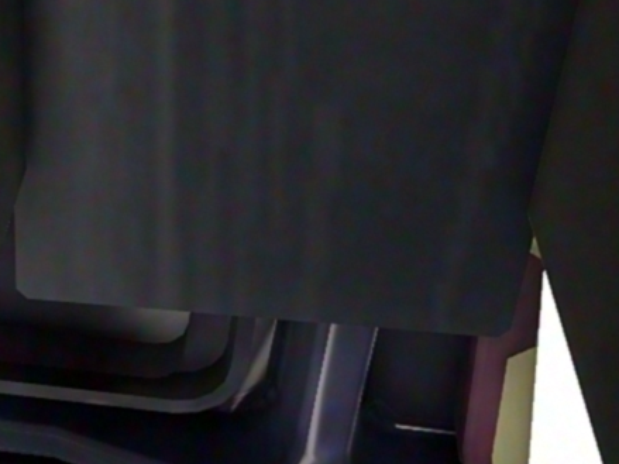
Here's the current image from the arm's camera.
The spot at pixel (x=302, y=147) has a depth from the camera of 7.4cm.
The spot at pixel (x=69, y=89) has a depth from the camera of 7.2cm.
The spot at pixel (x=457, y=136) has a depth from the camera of 7.4cm.
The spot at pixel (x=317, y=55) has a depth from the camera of 7.1cm.
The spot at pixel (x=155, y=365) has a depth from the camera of 12.0cm.
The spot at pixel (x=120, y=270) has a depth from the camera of 7.9cm.
